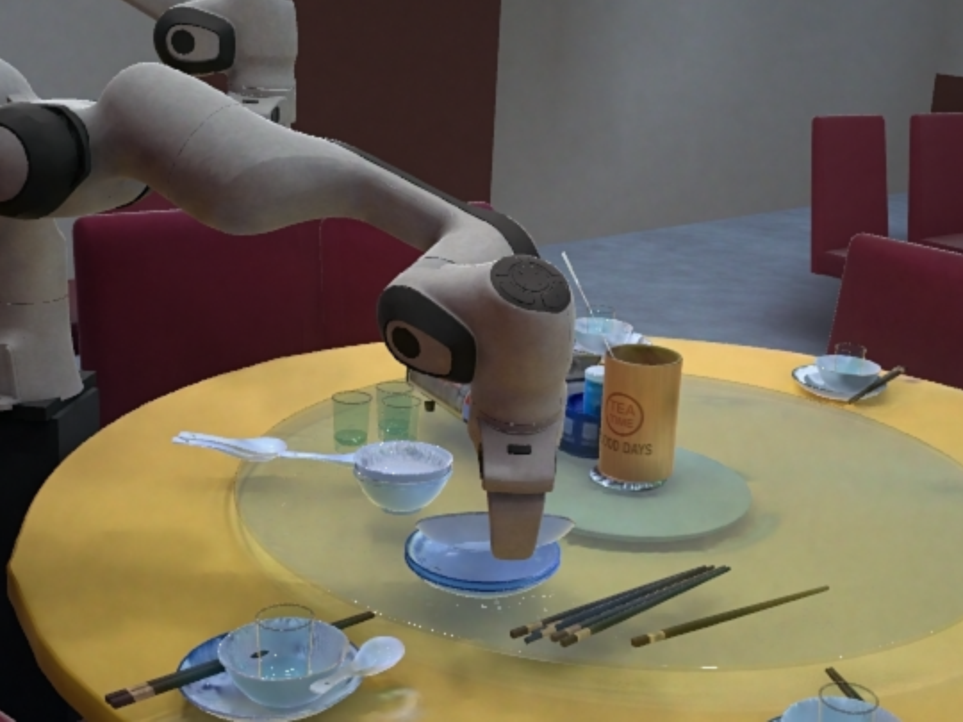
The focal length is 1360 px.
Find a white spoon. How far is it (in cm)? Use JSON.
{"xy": [257, 448], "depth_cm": 168.8}
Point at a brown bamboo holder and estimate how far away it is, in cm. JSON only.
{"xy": [633, 384], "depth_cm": 168.3}
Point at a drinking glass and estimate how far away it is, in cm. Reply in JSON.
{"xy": [282, 655], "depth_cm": 118.5}
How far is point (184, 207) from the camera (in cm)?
122.2
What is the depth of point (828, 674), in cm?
130.1
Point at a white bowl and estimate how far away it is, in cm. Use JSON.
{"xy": [386, 460], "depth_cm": 161.7}
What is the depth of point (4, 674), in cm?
197.6
